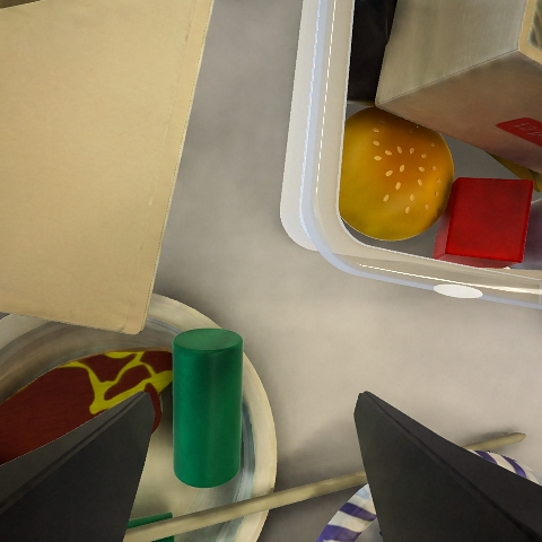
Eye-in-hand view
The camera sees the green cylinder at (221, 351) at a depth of 157mm.
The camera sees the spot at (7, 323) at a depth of 170mm.
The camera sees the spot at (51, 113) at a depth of 68mm.
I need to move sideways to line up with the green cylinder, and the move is 13mm to the left.
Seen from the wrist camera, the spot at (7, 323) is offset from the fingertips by 105mm to the left.
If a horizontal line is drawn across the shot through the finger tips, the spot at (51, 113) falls above it.
